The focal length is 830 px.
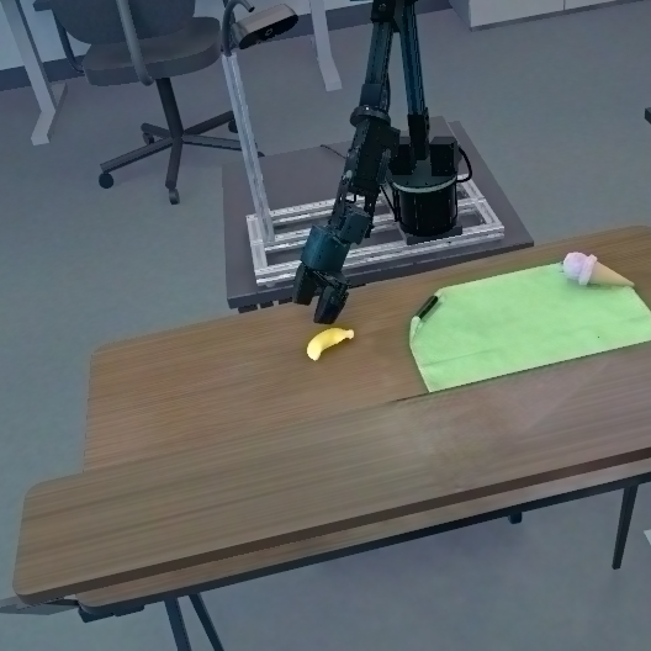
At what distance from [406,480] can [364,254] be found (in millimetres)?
605

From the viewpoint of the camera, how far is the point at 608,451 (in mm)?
679

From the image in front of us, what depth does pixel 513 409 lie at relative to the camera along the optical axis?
0.735 metres

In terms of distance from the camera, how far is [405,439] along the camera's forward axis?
725 millimetres

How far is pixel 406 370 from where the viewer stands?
0.994m

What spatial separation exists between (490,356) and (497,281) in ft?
0.517

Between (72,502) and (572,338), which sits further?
(572,338)

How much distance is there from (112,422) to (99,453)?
0.168 feet

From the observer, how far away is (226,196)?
1.513 meters

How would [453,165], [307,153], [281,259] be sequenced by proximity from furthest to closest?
[307,153] → [281,259] → [453,165]

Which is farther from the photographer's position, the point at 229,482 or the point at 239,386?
the point at 239,386

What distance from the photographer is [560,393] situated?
742 mm

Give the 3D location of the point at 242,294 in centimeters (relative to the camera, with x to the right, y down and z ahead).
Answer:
(-12.5, -4.7, 125.0)

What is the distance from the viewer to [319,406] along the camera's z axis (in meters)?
0.965

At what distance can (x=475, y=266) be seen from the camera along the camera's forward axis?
1.148 m

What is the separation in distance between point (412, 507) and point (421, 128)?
656 mm

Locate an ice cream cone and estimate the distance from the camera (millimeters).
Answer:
(598, 271), 1048 millimeters

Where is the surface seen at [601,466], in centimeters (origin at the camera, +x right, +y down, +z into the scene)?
(22.8, 11.7, 68.0)
